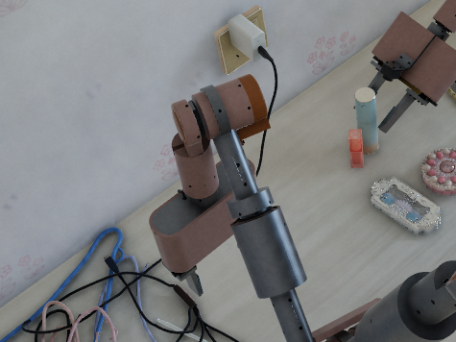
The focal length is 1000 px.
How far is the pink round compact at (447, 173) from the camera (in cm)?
168.1
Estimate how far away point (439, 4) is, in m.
1.857
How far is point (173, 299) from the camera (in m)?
1.489
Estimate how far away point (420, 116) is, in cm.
168.6
